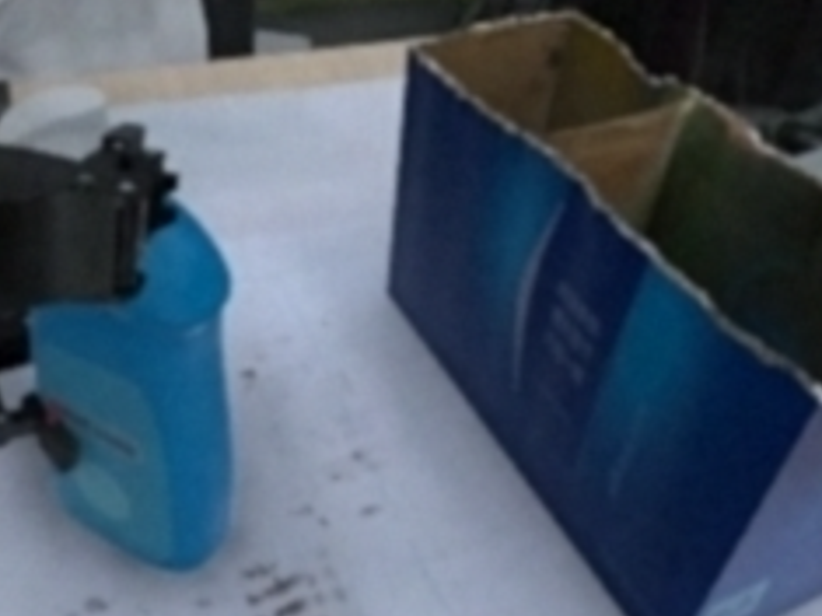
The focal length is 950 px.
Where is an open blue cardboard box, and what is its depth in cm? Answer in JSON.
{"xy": [746, 341], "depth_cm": 30.5}
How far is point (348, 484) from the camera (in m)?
0.446
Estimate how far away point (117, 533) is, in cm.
40.2
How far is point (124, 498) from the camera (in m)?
0.385
